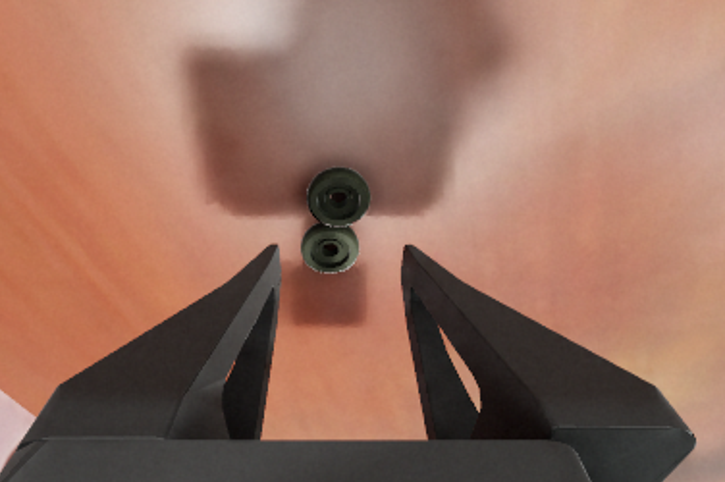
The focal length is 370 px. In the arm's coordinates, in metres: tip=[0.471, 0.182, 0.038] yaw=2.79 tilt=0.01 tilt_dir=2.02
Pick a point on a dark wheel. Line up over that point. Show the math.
Dark wheel: pixel (322, 213)
Going straight down, the gripper lands at: (337, 188)
Offset right in the picture ≈ -0.006 m
Offset up in the picture ≈ -0.009 m
Picture right, in the arm's axes = (cos(yaw), sin(yaw)) = (cos(2.79), sin(2.79)) = (-0.939, 0.344)
Picture up, in the arm's axes = (-sin(yaw), cos(yaw)) = (-0.344, -0.939)
Move = offset right * picture right + offset up * picture up = -0.006 * (-0.939, 0.344) + (-0.009) * (-0.344, -0.939) = (0.009, 0.006) m
New position = tip + move = (0.471, 0.182) + (0.009, 0.006) = (0.480, 0.188) m
Distance to move = sqrt(0.009^2 + 0.006^2) = 0.011 m
Already lined up (within 0.02 m)? 0.011 < 0.02, so yes
